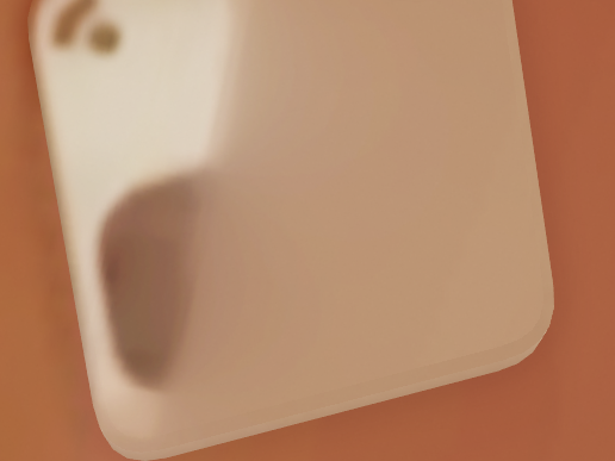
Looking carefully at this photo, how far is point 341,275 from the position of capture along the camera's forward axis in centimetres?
38.0

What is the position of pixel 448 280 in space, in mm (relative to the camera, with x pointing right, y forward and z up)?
(23, 380, -8)

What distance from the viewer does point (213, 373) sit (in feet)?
1.232

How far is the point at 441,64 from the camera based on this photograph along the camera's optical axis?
0.388m

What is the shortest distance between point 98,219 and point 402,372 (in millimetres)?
55

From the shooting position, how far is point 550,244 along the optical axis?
394 millimetres

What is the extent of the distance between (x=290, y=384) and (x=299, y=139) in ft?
0.133

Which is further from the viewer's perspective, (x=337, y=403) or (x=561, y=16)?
(x=561, y=16)

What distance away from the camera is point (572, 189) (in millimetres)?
396

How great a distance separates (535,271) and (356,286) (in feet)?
0.095

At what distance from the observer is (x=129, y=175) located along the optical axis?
383 mm

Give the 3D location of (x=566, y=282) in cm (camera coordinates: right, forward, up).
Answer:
(4.3, 39.2, -0.9)

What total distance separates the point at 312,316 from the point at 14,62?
0.070m

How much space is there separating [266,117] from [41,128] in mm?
40

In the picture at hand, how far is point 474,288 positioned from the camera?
0.379m

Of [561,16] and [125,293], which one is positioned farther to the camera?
[561,16]

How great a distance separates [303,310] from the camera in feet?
1.241

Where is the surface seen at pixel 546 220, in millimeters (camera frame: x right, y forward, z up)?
(40, 395, 2)

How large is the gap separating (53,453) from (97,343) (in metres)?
0.021

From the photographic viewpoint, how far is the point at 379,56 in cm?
38.8

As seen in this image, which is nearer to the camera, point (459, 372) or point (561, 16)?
point (459, 372)
